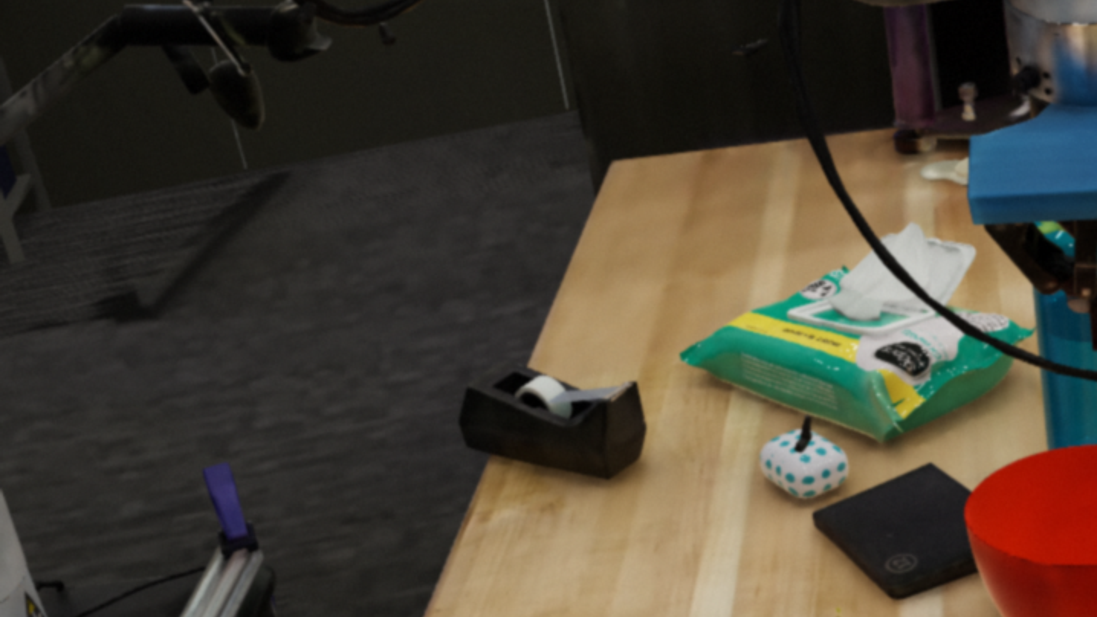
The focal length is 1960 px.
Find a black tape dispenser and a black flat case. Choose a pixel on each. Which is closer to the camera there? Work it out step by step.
Black tape dispenser: pixel (555, 411), depth ≈ 142.7 cm
Black flat case: pixel (899, 539), depth ≈ 124.7 cm
Comparison: 124.7 < 142.7
Answer: black flat case
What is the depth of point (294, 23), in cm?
141.7
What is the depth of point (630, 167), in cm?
202.9
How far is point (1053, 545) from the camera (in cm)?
119.8
